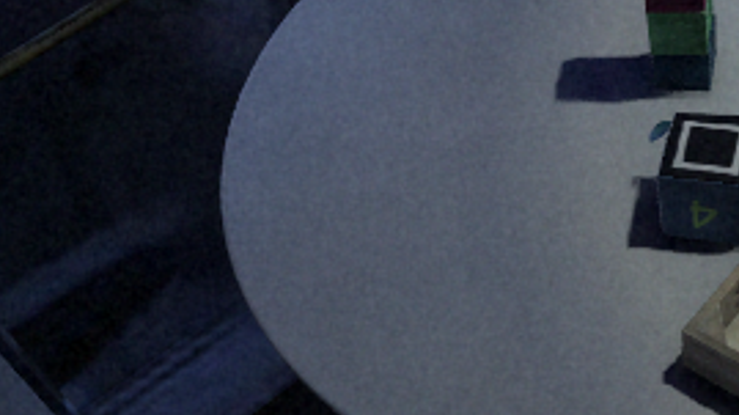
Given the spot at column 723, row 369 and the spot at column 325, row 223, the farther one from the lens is the spot at column 325, row 223.
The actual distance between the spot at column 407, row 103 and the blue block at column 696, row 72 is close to 30.0 cm.
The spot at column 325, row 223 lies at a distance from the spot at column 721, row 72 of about 42.4 cm.
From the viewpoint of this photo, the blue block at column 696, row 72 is 110.1 cm away.
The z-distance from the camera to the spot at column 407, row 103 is 120.8 cm.
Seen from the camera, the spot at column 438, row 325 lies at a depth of 101.2 cm.
